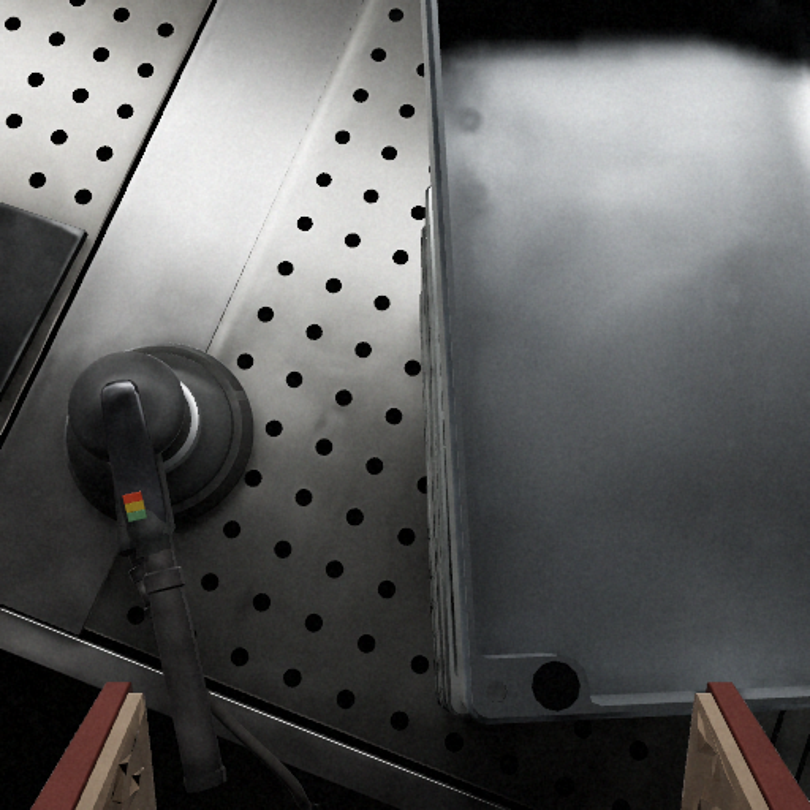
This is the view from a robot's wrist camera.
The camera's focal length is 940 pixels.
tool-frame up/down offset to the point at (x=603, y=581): Down 5.4cm.
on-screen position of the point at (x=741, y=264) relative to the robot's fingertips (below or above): Above.
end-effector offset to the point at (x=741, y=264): Right 10.9cm, up 3.3cm, forward 20.0cm.
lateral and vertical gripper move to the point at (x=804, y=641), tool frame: Right 11.8cm, down 6.9cm.
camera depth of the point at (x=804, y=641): 28.4cm.
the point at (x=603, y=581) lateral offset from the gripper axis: Right 5.9cm.
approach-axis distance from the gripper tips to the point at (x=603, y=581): 14.5cm.
